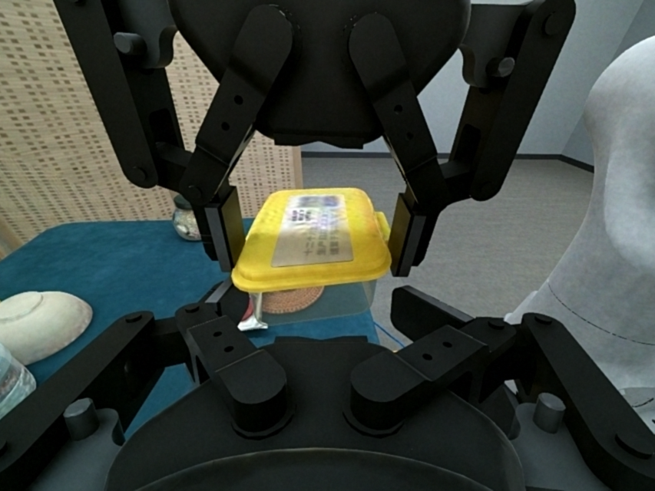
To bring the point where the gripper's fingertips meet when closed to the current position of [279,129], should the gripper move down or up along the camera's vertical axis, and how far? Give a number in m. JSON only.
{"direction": "up", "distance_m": 0.061}

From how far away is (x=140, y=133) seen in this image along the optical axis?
0.086 meters

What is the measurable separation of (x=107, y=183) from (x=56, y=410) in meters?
0.979

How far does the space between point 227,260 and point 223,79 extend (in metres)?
0.073

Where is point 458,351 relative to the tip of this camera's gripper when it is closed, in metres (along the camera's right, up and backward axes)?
(0.038, -0.007, 0.084)

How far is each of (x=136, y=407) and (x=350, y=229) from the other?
0.113 m

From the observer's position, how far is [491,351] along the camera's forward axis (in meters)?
0.077

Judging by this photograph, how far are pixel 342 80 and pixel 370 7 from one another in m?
0.018

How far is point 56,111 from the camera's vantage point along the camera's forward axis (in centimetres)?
66.5

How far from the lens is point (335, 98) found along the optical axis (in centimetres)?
8.1

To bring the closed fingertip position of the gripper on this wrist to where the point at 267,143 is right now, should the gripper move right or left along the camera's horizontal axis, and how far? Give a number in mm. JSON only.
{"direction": "left", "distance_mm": 206}

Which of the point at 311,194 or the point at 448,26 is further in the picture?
the point at 311,194

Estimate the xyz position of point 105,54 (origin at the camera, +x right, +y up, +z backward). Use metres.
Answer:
(-0.062, 0.054, -0.074)

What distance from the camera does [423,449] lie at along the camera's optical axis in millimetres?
51

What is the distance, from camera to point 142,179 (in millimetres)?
94

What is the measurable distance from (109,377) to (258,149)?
3.079ft

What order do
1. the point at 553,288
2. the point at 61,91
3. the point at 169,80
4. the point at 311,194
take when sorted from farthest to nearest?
the point at 169,80
the point at 61,91
the point at 553,288
the point at 311,194

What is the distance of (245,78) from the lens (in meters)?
0.073

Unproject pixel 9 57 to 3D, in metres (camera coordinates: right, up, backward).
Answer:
(-0.700, 0.414, -0.583)

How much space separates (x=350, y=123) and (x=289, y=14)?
32 mm

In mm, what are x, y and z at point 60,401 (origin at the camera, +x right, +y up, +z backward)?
(-63, -37, -62)

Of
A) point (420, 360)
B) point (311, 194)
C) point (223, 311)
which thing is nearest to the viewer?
point (420, 360)

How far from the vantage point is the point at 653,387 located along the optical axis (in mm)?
269

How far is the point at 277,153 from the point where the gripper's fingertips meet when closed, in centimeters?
87.4

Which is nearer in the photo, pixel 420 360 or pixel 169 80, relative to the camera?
pixel 420 360

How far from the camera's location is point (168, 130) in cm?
10.4

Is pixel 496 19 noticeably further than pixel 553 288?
No
